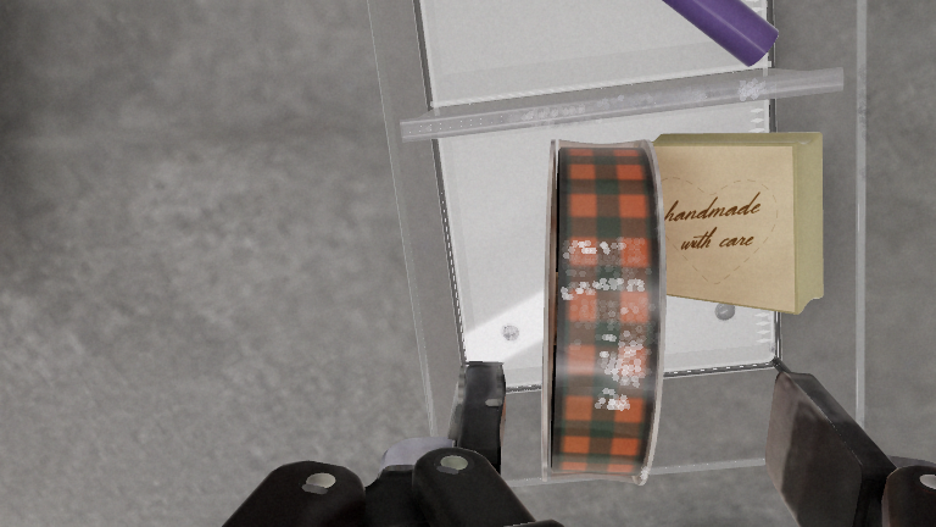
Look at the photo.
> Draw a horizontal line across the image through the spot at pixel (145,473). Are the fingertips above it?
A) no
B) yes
B
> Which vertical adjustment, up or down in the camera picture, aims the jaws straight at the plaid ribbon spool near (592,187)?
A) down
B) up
B
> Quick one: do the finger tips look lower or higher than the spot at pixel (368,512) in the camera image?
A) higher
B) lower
A
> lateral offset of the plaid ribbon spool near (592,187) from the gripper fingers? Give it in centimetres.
left: 0.4 cm
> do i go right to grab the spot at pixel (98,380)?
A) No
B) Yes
A
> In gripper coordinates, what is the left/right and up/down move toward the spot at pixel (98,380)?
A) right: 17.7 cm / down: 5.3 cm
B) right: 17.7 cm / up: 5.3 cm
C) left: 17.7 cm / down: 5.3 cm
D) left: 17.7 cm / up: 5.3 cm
C
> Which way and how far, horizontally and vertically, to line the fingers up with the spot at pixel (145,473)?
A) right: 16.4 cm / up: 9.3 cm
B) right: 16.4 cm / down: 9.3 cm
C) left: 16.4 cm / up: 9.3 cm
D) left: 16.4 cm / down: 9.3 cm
D
